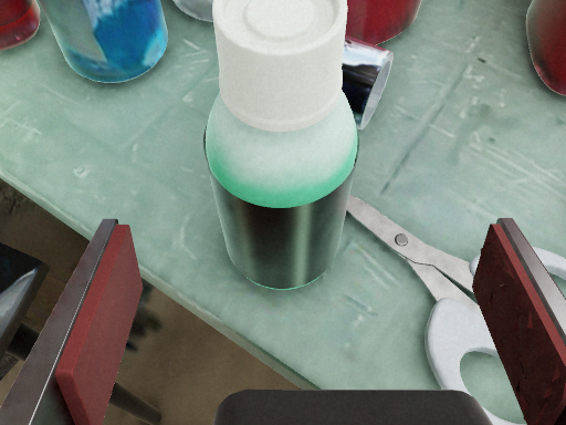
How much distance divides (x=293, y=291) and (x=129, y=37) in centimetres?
13.5

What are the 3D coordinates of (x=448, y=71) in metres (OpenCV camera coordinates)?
(0.083, -0.071, 0.266)

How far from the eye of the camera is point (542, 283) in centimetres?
10.7

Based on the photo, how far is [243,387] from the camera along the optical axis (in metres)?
0.907

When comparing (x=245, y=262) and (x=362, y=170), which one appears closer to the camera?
(x=245, y=262)

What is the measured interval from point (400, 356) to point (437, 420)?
0.541 ft

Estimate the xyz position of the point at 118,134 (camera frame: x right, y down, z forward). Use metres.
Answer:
(-0.077, -0.037, 0.249)

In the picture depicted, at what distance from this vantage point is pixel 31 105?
0.257 m

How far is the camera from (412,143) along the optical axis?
245 mm

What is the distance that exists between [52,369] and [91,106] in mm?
191

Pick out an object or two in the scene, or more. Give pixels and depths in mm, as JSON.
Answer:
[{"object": "scissors", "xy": [470, 331], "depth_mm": 195}]

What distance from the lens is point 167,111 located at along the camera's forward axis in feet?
0.836

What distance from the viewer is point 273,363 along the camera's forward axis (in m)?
0.211

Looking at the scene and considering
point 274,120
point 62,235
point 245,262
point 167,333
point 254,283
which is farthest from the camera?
point 167,333

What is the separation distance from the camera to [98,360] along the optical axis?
0.104 m

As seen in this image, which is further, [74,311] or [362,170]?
[362,170]

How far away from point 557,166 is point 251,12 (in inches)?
7.15

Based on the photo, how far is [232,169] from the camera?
0.468ft
